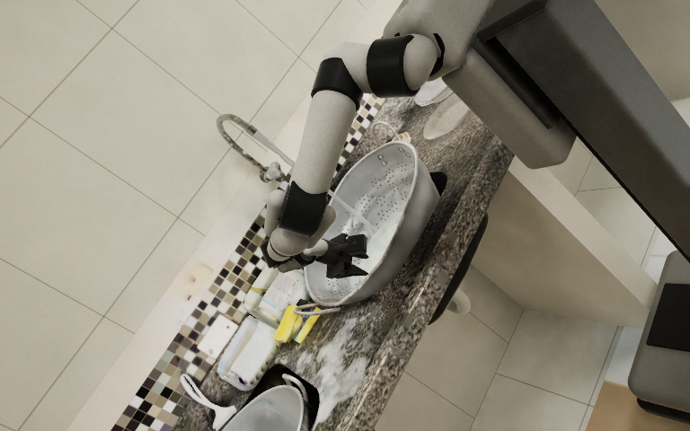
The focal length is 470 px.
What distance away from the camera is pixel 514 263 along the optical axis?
1.635m

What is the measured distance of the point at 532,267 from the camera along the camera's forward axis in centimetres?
158.2

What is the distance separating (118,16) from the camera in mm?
1328

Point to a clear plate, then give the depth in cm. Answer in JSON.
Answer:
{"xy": [458, 109], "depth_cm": 140.5}

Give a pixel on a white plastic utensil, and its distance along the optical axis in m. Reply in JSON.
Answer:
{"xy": [225, 415], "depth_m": 1.325}

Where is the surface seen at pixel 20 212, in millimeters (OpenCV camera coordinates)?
(-829, -8, 1203)

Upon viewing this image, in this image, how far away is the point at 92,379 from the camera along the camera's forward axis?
1258 millimetres

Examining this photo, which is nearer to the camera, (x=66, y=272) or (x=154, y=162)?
(x=66, y=272)

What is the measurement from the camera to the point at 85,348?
49.41 inches

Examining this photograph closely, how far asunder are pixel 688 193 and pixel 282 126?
1.102m

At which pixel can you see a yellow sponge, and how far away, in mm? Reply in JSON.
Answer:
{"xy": [286, 328], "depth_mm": 1261}

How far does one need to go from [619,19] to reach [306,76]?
1290mm

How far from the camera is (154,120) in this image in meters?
1.358

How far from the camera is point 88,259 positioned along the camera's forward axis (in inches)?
49.90

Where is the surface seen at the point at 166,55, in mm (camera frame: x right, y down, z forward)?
(-523, -470, 1382)

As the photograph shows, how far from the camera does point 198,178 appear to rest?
1407mm

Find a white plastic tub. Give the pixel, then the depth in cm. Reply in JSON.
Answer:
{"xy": [253, 352], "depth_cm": 130.0}

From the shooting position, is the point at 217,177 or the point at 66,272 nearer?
the point at 66,272

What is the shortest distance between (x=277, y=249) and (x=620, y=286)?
1085mm

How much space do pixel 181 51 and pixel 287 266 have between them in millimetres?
786

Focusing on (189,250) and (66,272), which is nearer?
(66,272)
